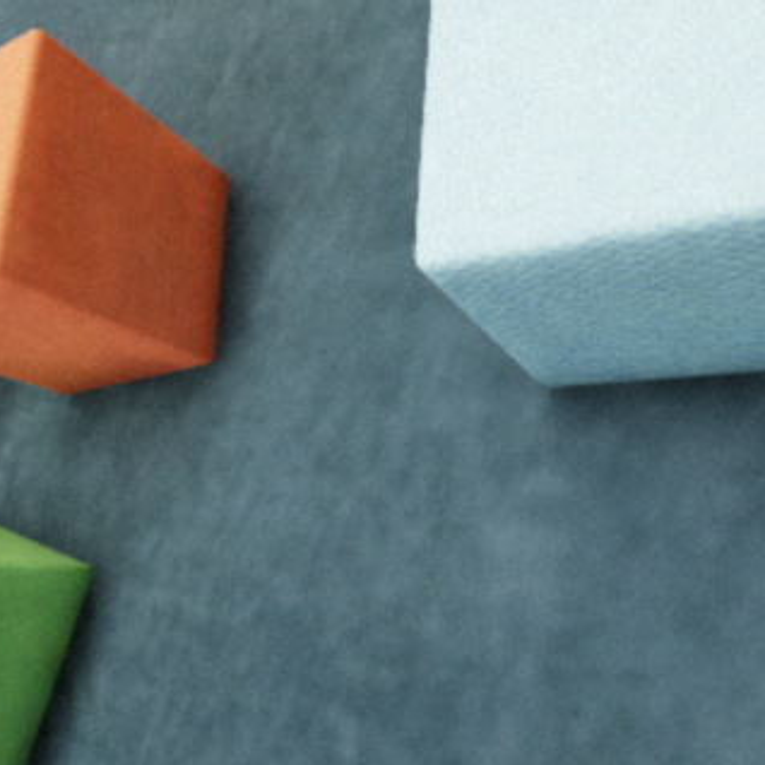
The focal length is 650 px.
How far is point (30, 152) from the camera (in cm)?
15.8
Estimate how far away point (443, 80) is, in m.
0.10
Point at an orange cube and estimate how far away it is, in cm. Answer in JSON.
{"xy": [20, 147], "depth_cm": 15.6}
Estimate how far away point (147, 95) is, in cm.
26.2
